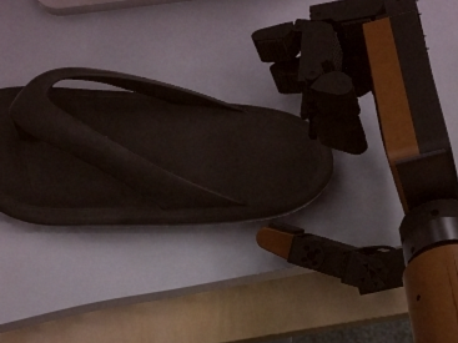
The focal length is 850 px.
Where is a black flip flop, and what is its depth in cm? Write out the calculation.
Position in the image: (212, 173)
Opposite edges: (167, 83), (167, 227)
Span in the image = 227 − 83 = 144 px
Actual span ≈ 10.8 cm
Distance = focal length × actual span ÷ span in the image = 850 × 10.8 ÷ 144 = 63.8 cm
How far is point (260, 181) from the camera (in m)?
0.633
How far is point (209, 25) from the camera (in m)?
0.721
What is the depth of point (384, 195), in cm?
66.3
